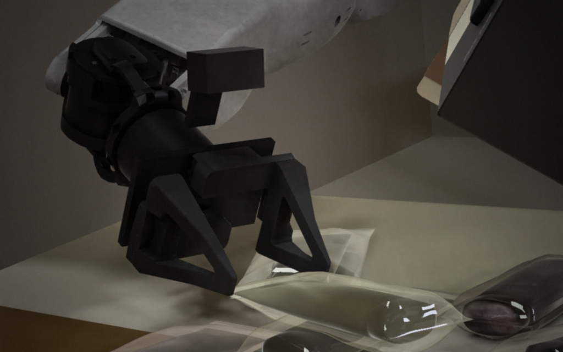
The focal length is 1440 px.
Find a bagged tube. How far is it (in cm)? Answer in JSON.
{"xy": [387, 320], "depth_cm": 74.9}
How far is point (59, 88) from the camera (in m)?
1.00
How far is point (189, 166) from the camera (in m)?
0.91
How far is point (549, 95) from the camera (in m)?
0.43
